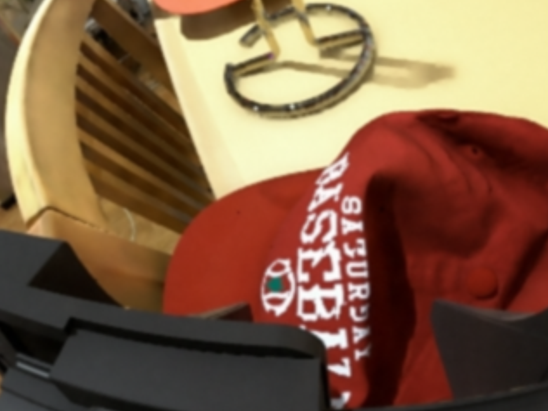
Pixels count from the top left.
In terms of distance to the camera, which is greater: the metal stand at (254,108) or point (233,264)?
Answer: the metal stand at (254,108)
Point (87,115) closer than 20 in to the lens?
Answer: yes
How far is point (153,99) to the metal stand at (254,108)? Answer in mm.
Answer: approximately 287 mm
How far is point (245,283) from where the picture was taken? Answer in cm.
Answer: approximately 21.1 cm
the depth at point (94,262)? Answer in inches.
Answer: approximately 8.0 in
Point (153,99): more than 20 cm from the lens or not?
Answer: yes
